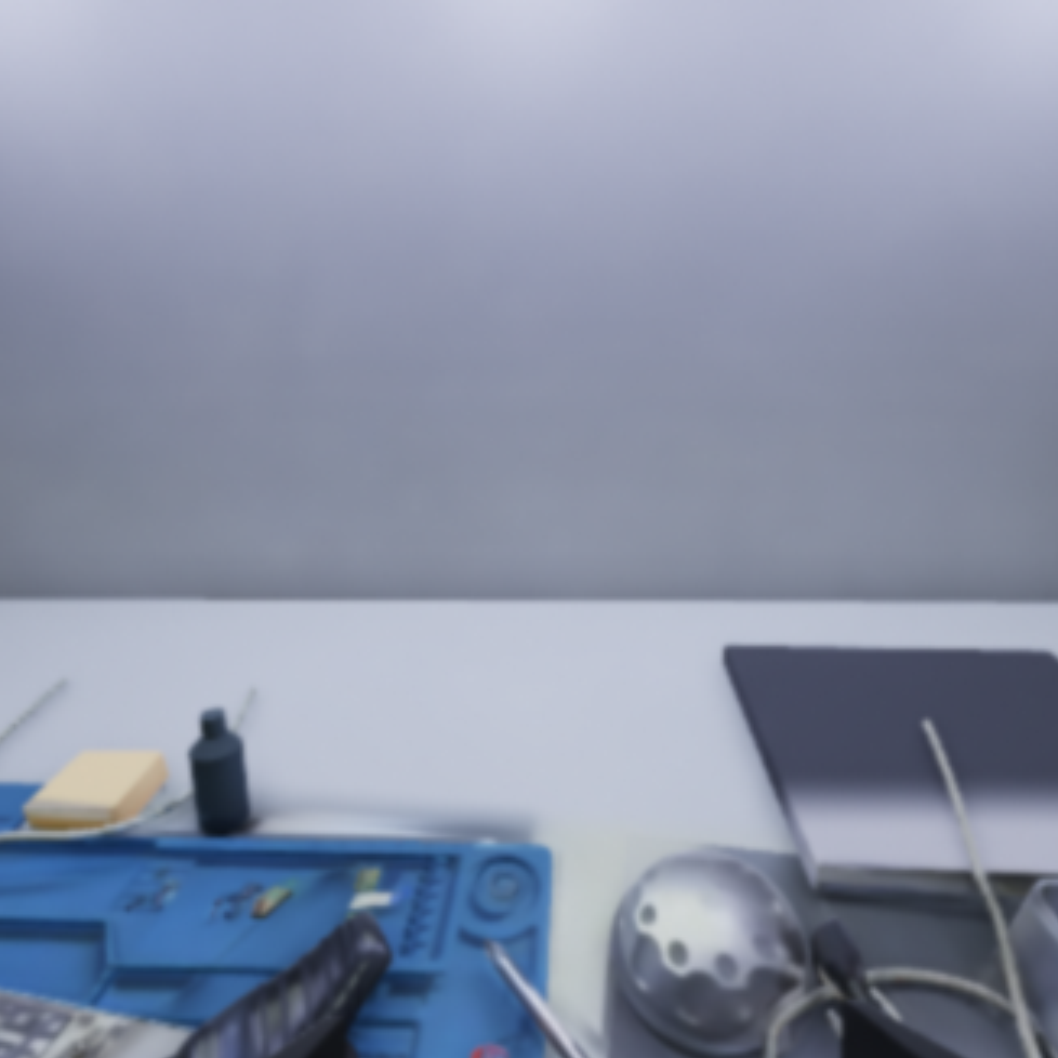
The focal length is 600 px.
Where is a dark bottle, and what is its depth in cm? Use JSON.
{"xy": [219, 796], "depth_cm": 32.7}
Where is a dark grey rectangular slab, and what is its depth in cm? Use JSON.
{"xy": [1030, 757], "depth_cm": 36.8}
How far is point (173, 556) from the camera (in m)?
0.58
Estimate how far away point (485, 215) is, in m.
0.47
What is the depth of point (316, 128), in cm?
44.7
